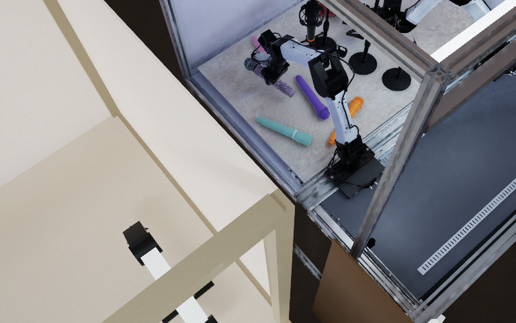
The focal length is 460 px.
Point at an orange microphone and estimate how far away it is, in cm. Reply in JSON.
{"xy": [356, 102], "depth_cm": 177.9}
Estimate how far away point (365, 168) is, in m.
1.68
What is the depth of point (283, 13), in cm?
208.0
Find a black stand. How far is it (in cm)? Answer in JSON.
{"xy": [404, 80], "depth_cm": 185.8}
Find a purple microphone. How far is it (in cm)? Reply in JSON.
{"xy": [324, 110], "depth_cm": 177.1}
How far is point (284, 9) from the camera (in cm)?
212.6
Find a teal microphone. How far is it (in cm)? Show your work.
Pixel: (302, 136)
Edges: (256, 120), (311, 141)
Size in pixels = sqrt((311 - 256)^2 + (141 - 120)^2) = 59 px
Real size: about 23.8 cm
Depth = focal length * real size / size in pixels = 460 * 23.8 / 59 = 185.6 cm
